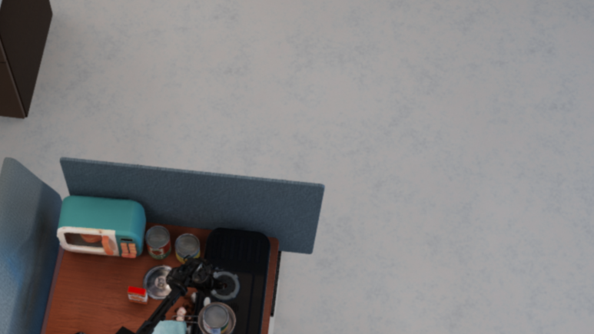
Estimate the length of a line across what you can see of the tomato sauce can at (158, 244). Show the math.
Real span ≈ 9.8 cm
Edges: (156, 225), (160, 259)
Span in the image = √((160 − 156)² + (259 − 225)²) = 34 px
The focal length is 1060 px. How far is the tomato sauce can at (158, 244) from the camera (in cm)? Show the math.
Depth = focal length × real span / span in the image = 1060 × 9.8 / 34 = 305.5 cm
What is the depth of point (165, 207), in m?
2.870
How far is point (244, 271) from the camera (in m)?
2.839
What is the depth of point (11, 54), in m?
3.598
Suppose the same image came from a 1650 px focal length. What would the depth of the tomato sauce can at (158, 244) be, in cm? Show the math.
Depth = focal length × real span / span in the image = 1650 × 9.8 / 34 = 475.6 cm
